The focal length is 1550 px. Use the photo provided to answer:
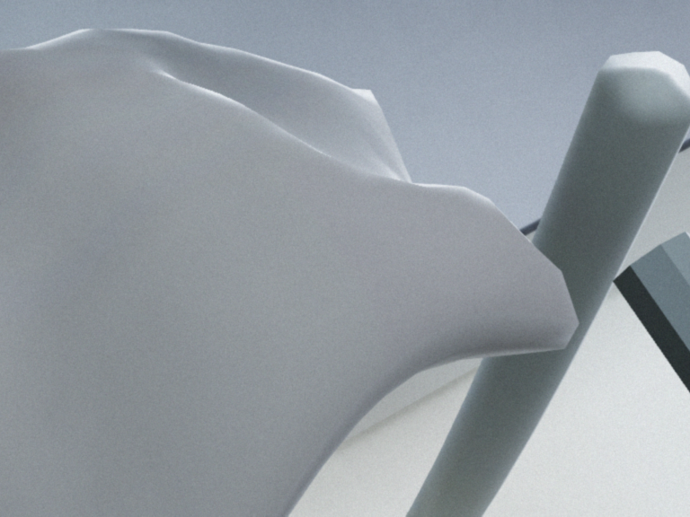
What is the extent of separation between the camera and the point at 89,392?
226 mm

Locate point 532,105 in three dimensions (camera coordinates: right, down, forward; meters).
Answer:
(0.061, -0.050, 0.502)

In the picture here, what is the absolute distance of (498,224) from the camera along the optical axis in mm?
237

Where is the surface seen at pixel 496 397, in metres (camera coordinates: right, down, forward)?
(0.033, 0.030, 0.339)

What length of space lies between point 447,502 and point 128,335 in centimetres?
18.2

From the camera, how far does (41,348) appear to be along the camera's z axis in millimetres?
231

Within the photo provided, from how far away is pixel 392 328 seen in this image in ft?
0.737

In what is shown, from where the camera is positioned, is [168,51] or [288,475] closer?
[288,475]

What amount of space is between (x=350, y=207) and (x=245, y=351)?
27 mm

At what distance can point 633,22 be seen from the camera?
0.520 m

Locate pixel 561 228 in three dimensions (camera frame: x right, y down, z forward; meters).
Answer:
(0.040, -0.006, 0.285)

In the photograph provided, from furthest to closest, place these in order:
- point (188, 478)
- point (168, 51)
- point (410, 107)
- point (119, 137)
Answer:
point (410, 107)
point (168, 51)
point (119, 137)
point (188, 478)

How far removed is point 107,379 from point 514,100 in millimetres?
298

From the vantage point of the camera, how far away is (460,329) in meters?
0.230

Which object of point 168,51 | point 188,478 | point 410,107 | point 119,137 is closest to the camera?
point 188,478

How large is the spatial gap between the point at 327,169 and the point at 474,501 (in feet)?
0.568

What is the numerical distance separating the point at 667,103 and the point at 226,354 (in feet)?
0.290

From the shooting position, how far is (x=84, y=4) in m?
0.487

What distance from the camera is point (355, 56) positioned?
0.497 metres

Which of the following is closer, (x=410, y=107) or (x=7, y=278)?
(x=7, y=278)

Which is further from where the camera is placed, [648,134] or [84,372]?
[648,134]

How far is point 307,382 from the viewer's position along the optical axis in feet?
0.724
